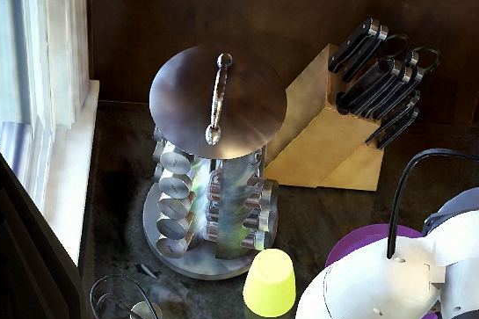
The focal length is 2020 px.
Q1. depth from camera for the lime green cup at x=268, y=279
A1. As far as I can tell, the lime green cup at x=268, y=279 is 2.81 metres from the camera.

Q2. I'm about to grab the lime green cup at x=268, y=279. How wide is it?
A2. Width-wise, the lime green cup at x=268, y=279 comes in at 0.07 metres.

